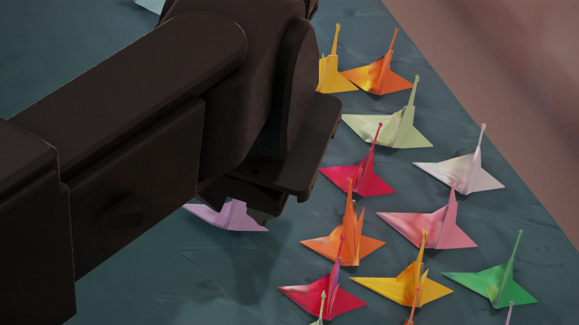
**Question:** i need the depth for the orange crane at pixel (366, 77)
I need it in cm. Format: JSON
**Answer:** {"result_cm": 127.4}

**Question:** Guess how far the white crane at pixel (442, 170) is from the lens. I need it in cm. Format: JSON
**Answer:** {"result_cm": 122.6}

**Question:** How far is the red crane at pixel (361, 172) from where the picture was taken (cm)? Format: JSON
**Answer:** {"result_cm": 118.1}

